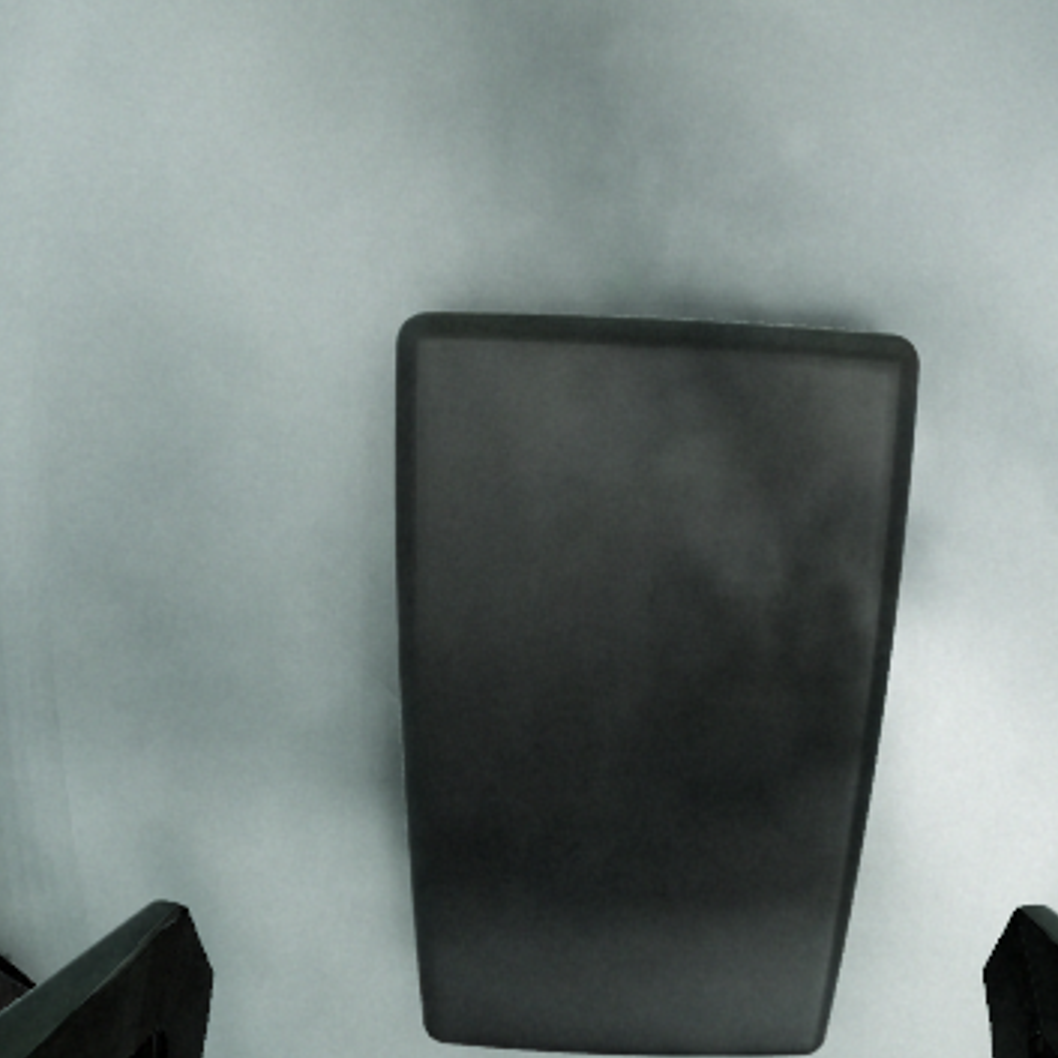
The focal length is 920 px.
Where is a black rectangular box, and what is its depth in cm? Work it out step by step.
Pixel: (555, 666)
Opposite edges: (399, 678), (886, 694)
Size in pixels = sqrt((886 - 399)**2 + (694 - 678)**2) = 487 px
Physical size ~ 6.7 cm
Distance = focal length * physical size / size in pixels = 920 * 6.7 / 487 = 12.7 cm
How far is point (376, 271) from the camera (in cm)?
12.7
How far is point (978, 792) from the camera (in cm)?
14.5
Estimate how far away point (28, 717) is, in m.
0.144
